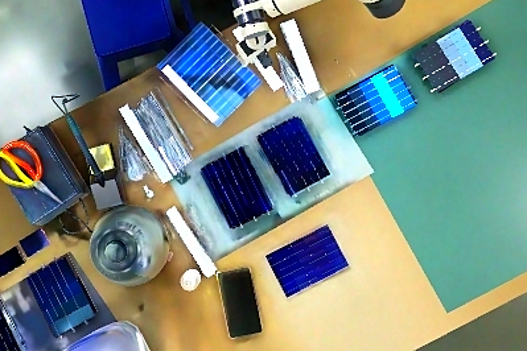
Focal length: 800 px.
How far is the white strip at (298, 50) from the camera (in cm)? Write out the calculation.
Actual size ≈ 18.1 cm
Edges: (288, 22), (313, 90)
Size in the image = √((313 - 288)² + (90 - 22)²) = 72 px
Depth = focal length × actual size / size in the image = 800 × 18.1 / 72 = 201.1 cm
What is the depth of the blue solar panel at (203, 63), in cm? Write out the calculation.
Actual size ≈ 21.8 cm
Edges: (181, 41), (242, 102)
Size in the image = √((242 - 181)² + (102 - 41)²) = 86 px
Depth = focal length × actual size / size in the image = 800 × 21.8 / 86 = 202.8 cm
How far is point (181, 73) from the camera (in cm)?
201.3
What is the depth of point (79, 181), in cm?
196.2
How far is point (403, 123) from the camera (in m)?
1.956
